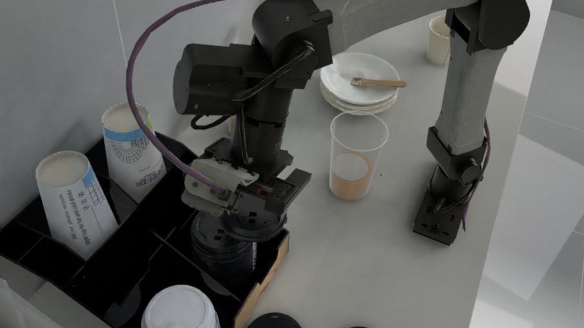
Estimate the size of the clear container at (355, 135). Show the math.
Physical span ≈ 15.0 cm
Edge pixels: (358, 199), (359, 110)
Apparent span = √((359 − 358)² + (199 − 110)²) = 89 px
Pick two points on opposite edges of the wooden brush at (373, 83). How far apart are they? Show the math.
Physical span ≈ 11.8 cm
Edge pixels: (350, 82), (407, 85)
Apparent span = √((407 − 350)² + (85 − 82)²) = 57 px
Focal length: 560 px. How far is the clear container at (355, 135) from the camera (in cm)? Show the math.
Distance from the camera = focal length × physical span / apparent span = 560 × 15.0 / 89 = 94.4 cm
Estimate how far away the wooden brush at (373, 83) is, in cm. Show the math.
Distance from the camera = focal length × physical span / apparent span = 560 × 11.8 / 57 = 115.9 cm
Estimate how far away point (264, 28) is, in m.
0.566
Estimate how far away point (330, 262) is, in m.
0.855
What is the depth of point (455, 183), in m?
0.888
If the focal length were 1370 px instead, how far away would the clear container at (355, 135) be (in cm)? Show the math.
Distance from the camera = focal length × physical span / apparent span = 1370 × 15.0 / 89 = 230.9 cm
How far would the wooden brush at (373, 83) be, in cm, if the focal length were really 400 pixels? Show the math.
Distance from the camera = focal length × physical span / apparent span = 400 × 11.8 / 57 = 82.8 cm
